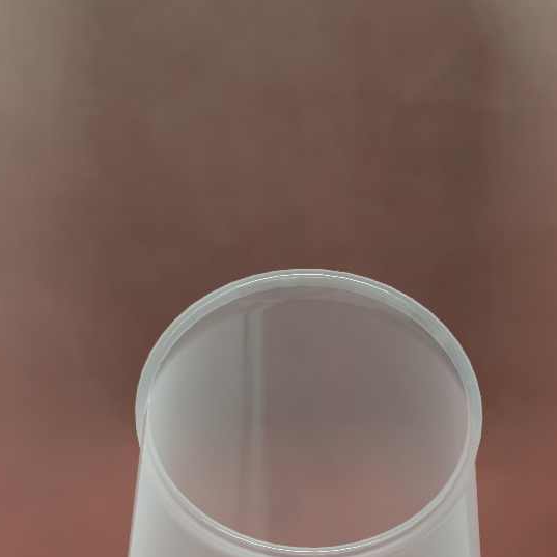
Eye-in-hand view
Between the spot at pixel [113, 518] and the spot at pixel [262, 44], the object deeper in the scene is the spot at pixel [113, 518].
The spot at pixel [201, 139] is at a depth of 15cm.
Seen from the camera, the spot at pixel [503, 323] lies at a depth of 16cm.
